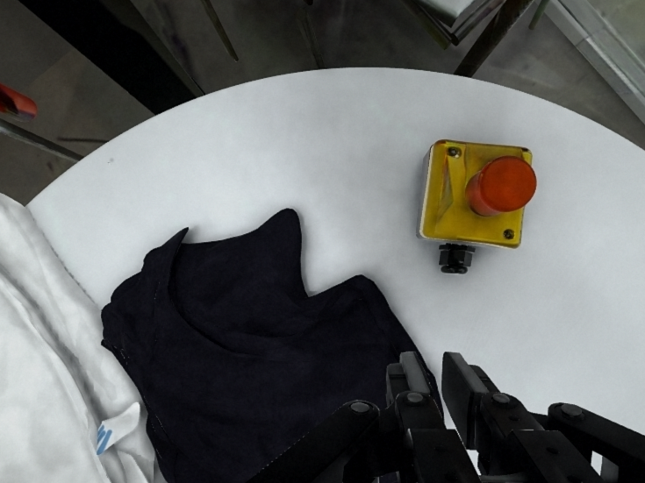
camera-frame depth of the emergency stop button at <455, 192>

27.3 cm

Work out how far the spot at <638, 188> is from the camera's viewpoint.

32.5 cm

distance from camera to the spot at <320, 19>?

109.4 cm

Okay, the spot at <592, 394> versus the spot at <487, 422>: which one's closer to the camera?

the spot at <487, 422>

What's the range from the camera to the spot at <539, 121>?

33.5 cm

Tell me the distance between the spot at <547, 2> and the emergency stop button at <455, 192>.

98.0 cm

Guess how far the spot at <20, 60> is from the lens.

112.1 cm

